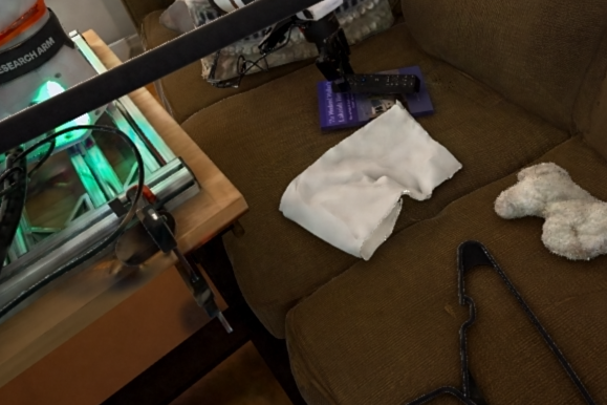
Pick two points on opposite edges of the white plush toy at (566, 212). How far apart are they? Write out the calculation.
Physical size ≈ 9.9 cm
Endpoints: (544, 245), (582, 189)
Size in pixels = √((582 − 544)² + (245 − 189)²) = 68 px
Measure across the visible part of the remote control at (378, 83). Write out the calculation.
Physical size ≈ 18.3 cm
Endpoints: (331, 83), (420, 83)
Size in pixels = 420 − 331 = 89 px
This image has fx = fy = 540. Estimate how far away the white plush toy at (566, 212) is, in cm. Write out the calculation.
Distance = focal length × physical size / size in pixels = 540 × 9.9 / 68 = 78.6 cm
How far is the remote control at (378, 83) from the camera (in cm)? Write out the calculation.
Distance = focal length × physical size / size in pixels = 540 × 18.3 / 89 = 111.0 cm
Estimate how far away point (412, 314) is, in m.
0.764
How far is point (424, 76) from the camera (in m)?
1.185
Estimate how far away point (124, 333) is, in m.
1.403
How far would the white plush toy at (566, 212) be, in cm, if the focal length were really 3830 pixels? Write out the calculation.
Distance = focal length × physical size / size in pixels = 3830 × 9.9 / 68 = 557.6 cm
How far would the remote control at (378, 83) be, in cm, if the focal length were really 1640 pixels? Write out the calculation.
Distance = focal length × physical size / size in pixels = 1640 × 18.3 / 89 = 337.2 cm
